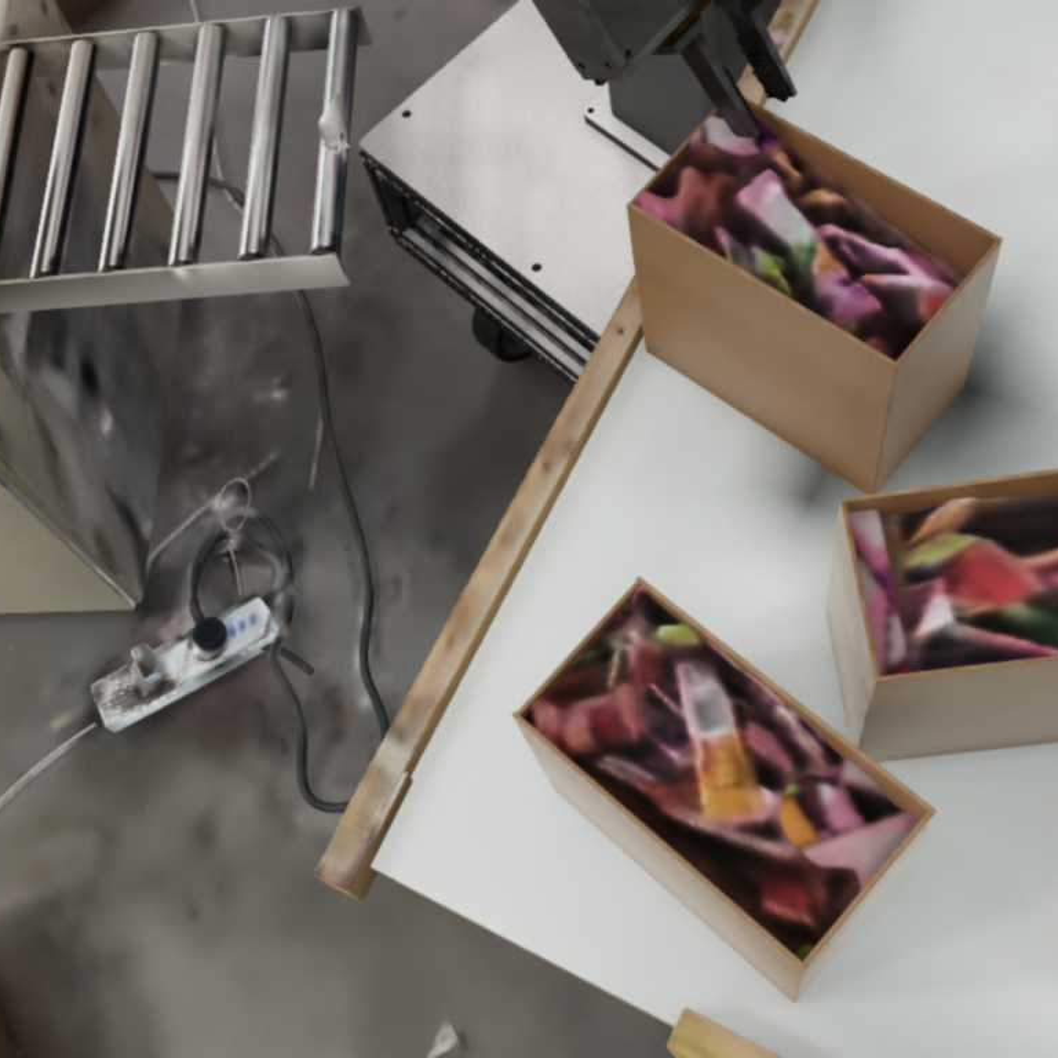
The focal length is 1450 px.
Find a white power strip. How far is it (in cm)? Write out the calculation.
Pixel: (229, 646)
Opposite edges: (96, 705), (269, 612)
Span in pixels = sqrt((269 - 96)**2 + (705 - 612)**2) = 196 px
True span ~ 23.6 cm
Depth = focal length * true span / span in pixels = 1450 * 23.6 / 196 = 174.6 cm
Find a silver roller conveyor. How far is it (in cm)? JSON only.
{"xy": [189, 37], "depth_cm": 142.6}
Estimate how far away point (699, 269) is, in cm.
89.4
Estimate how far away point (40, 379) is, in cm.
148.5
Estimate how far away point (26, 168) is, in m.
1.471
